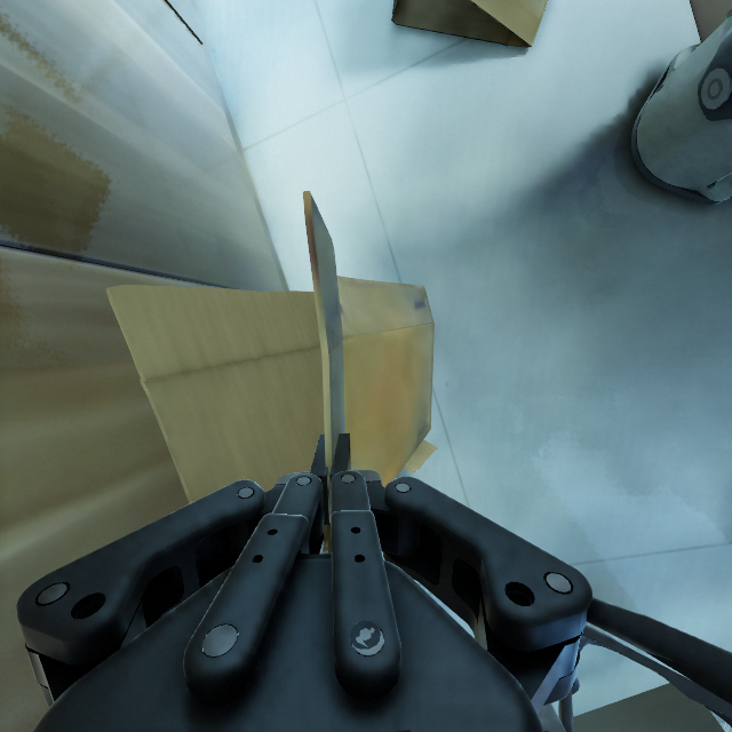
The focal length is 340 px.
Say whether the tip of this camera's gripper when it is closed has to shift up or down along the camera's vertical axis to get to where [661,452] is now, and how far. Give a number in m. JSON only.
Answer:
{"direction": "down", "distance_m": 0.084}

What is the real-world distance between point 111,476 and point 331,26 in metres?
0.68

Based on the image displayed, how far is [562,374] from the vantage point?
511mm

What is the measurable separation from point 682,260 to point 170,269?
2.060 feet

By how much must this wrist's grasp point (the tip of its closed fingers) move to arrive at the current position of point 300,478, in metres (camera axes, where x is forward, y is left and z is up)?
(-0.047, 0.008, 0.003)

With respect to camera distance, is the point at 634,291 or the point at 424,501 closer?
the point at 424,501

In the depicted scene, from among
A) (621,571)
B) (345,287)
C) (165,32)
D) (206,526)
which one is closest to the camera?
(206,526)

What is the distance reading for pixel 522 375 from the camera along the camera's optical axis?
0.52 m

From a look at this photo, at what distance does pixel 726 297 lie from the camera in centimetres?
45.9

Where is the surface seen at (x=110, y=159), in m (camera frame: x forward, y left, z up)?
(0.274, 0.205, 0.166)

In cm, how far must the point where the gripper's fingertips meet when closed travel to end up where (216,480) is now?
6.3

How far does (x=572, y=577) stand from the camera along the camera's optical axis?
7.7 centimetres

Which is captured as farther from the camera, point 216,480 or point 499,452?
point 499,452

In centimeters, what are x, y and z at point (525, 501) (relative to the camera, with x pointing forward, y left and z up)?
(54.2, -25.3, -21.5)

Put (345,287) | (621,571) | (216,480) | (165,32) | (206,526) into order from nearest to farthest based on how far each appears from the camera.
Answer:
(206,526), (216,480), (345,287), (165,32), (621,571)

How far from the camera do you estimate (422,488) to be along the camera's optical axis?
0.11 metres

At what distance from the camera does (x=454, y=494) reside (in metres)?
0.56

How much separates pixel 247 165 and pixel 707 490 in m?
0.86

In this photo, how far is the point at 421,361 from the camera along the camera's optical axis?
1.131ft

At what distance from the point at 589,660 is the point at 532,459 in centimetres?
34.1

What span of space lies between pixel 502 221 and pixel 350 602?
55.1 centimetres

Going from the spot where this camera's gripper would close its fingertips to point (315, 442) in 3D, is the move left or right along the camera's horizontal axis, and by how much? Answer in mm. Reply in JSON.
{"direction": "left", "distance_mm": 22}

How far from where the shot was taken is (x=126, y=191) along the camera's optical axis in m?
0.28

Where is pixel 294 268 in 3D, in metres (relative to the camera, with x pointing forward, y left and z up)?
(0.582, 0.122, 0.167)

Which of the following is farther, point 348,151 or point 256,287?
point 348,151

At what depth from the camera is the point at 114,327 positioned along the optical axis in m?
0.23

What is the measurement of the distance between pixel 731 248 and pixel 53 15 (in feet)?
2.49
